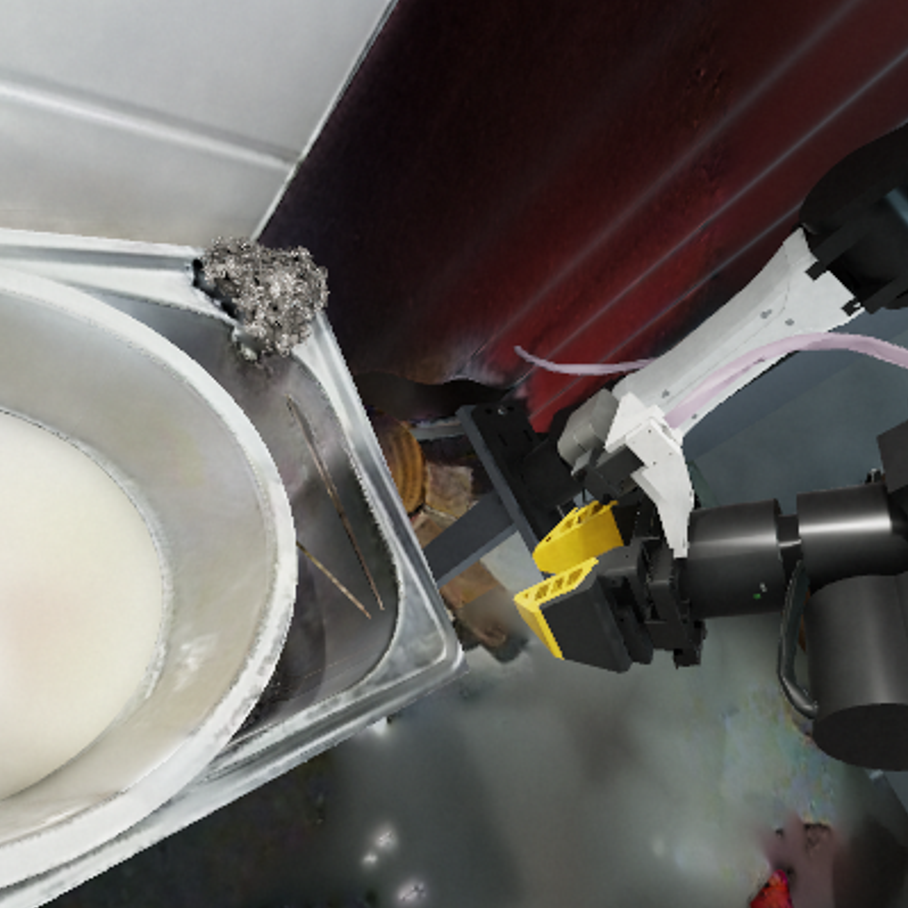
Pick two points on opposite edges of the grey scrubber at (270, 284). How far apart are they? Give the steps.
True size ≈ 8.3 cm
Opposite edges: (227, 241), (306, 320)
Apparent size = √((306 − 227)² + (320 − 241)²) = 112 px
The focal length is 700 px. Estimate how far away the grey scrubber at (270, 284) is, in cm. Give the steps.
Depth = focal length × true size / apparent size = 700 × 8.3 / 112 = 51.9 cm
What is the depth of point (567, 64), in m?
0.569
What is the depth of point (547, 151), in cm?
66.7
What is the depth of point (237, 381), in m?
0.604
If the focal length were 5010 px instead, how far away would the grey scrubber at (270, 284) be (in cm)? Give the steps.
Depth = focal length × true size / apparent size = 5010 × 8.3 / 112 = 371.3 cm
